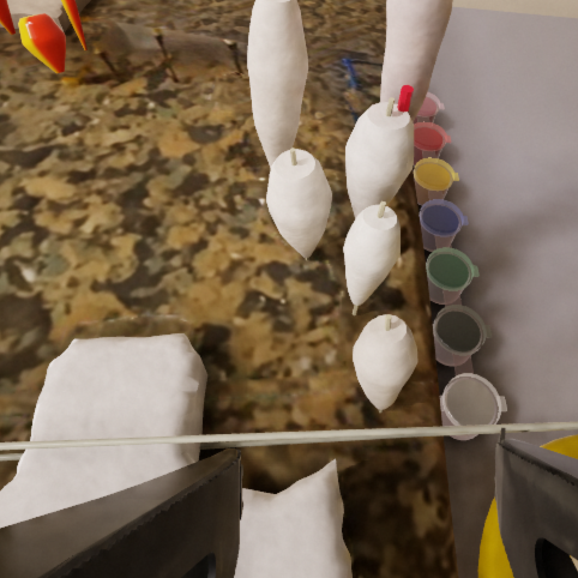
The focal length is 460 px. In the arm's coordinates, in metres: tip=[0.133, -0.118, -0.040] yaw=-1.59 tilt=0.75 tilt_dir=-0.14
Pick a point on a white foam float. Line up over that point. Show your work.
White foam float: at (380, 345)
Going straight down, the gripper lands at: (344, 512)
Error right in the picture ≈ 0.005 m
Error up in the picture ≈ 0.032 m
Picture right, in the arm's axes = (cos(yaw), sin(yaw)) = (cos(-1.59), sin(-1.59)) = (-0.019, -1.000)
Picture up, in the arm's axes = (-sin(yaw), cos(yaw)) = (1.000, -0.019)
Move = error right * picture right + error up * picture up = 0.005 * (-0.019, -1.000) + 0.032 * (1.000, -0.019) = (0.032, -0.006) m
Target = tip + move = (0.133, -0.118) + (0.032, -0.006) = (0.165, -0.124) m
Length of the move = sqrt(0.032^2 + (-0.006)^2) = 0.033 m
Lined up before moving (within 0.02 m)? 0.033 >= 0.02, so no
